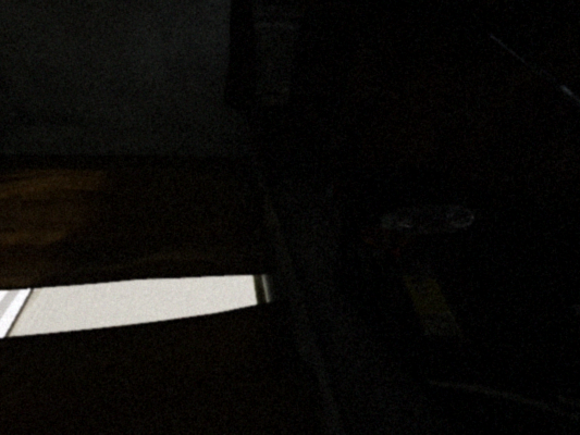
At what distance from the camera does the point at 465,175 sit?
35.38 inches

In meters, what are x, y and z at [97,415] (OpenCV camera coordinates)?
(-0.497, 0.508, 0.471)

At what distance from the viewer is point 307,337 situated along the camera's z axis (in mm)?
859

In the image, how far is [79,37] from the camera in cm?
132.5

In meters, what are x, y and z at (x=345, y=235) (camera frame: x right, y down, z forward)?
(0.229, 0.078, 0.911)

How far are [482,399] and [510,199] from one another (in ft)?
1.366

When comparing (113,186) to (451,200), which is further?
(113,186)

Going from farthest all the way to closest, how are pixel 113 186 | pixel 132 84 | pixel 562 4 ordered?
pixel 132 84, pixel 113 186, pixel 562 4

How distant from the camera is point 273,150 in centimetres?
134.0

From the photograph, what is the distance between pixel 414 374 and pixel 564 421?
0.961ft

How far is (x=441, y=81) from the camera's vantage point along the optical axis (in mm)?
975

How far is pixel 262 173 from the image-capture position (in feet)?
5.482

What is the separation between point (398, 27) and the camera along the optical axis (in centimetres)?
99.9

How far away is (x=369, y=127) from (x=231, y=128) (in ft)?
4.530

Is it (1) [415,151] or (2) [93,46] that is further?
(2) [93,46]

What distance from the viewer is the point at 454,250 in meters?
0.505

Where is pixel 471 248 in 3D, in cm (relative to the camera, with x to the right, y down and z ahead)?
(37.9, 6.6, 47.3)

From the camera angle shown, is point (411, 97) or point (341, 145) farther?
point (341, 145)

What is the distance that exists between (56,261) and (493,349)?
134.7 cm

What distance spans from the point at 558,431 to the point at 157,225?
4.312ft

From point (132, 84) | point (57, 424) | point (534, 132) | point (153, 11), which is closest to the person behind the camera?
point (57, 424)

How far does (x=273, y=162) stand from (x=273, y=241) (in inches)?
25.61

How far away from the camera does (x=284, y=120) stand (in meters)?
1.480
